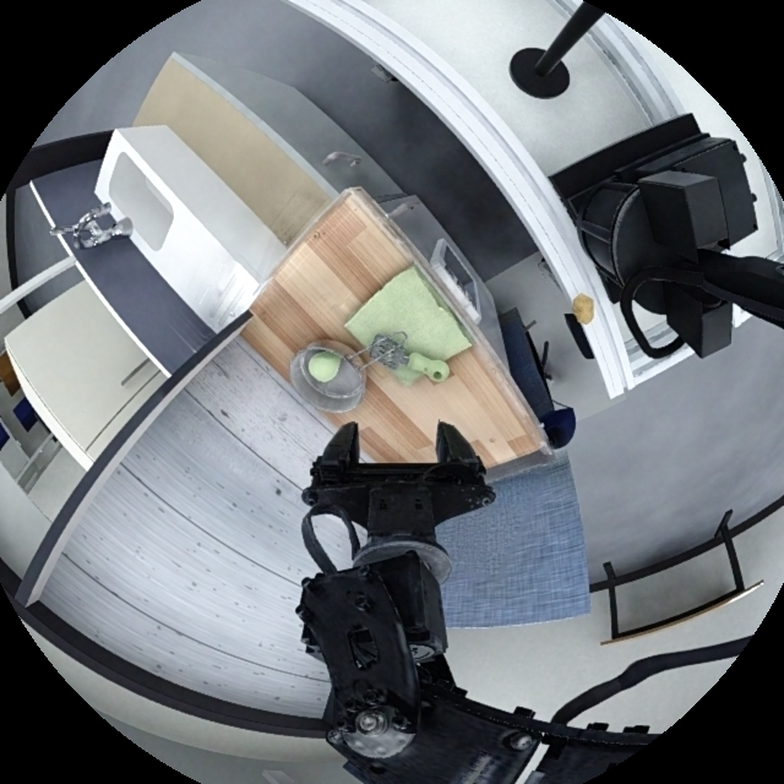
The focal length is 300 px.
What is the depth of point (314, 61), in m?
0.42
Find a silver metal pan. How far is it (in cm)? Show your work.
Pixel: (335, 395)
Opposite edges: (347, 346), (354, 407)
Size in pixels = √((354 − 347)² + (407 − 346)²) = 61 px
Actual size ≈ 7.7 cm
Distance from the camera = focal length × actual size / size in pixels = 300 × 7.7 / 61 = 37.9 cm
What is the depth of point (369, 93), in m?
0.48
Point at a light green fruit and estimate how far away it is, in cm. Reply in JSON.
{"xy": [324, 370], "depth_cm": 33.7}
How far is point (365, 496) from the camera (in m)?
0.14
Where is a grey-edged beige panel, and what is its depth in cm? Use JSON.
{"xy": [330, 169], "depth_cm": 32.6}
